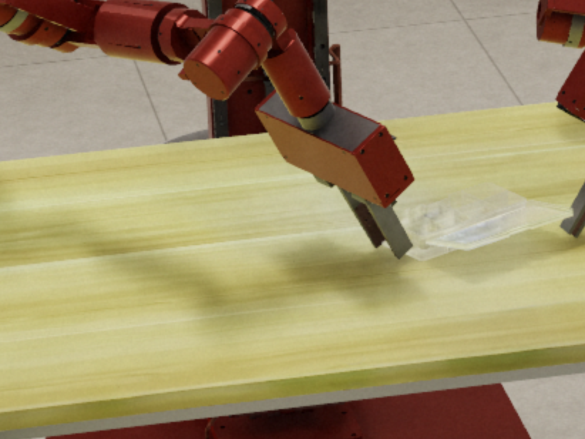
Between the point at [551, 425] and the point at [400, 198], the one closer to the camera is the point at [400, 198].
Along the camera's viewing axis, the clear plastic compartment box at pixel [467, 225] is 3.45 m out.
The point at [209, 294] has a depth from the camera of 3.38 m.
